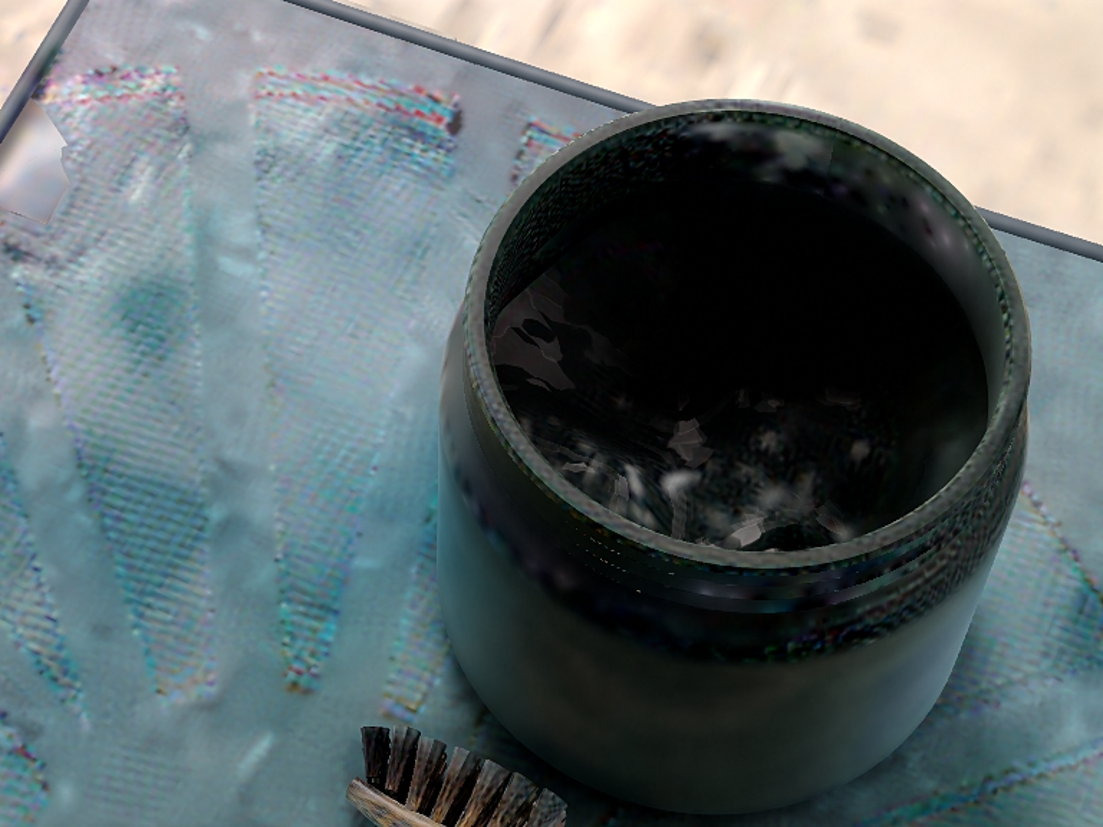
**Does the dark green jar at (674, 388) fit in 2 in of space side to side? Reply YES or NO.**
NO.

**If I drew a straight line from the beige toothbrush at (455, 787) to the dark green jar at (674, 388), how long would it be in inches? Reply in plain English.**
I get 2.9 in.

